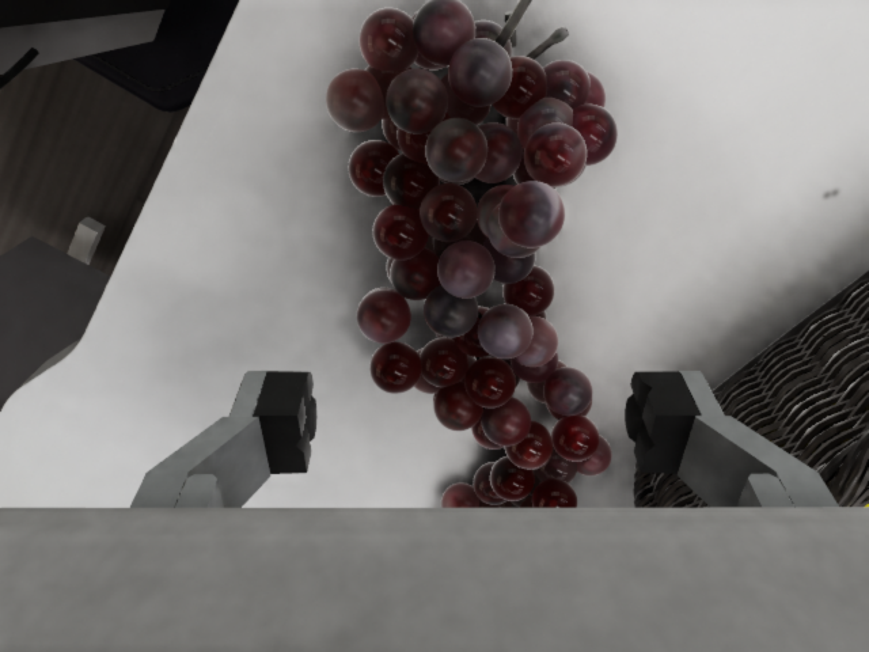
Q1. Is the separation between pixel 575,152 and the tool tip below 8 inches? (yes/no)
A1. yes

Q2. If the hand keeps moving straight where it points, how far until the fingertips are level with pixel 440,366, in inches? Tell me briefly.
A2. Roughly 2.9 inches ahead of the tips.

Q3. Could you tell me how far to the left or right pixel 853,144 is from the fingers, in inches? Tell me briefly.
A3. That's 5.8 inches to the right.

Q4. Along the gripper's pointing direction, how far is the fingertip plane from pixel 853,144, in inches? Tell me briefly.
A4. Approximately 4.7 inches.

